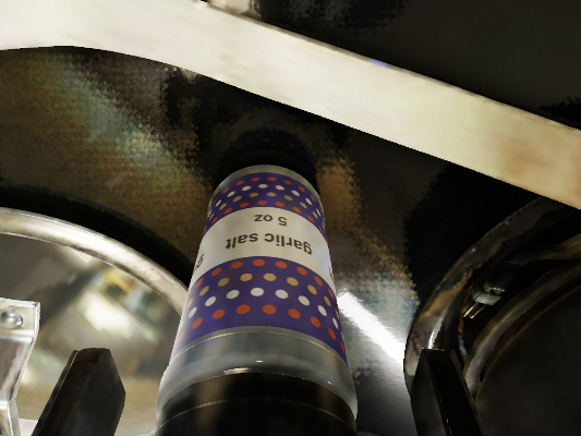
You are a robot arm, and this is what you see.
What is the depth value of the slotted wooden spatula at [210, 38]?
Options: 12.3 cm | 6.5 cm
12.3 cm
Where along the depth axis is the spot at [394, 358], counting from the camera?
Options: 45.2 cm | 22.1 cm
22.1 cm
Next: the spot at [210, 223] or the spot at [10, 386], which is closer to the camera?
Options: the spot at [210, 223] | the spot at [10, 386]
the spot at [210, 223]
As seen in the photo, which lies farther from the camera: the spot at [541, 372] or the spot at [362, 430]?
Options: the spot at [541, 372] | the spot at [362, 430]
the spot at [362, 430]
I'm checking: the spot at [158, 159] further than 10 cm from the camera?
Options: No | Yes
Yes
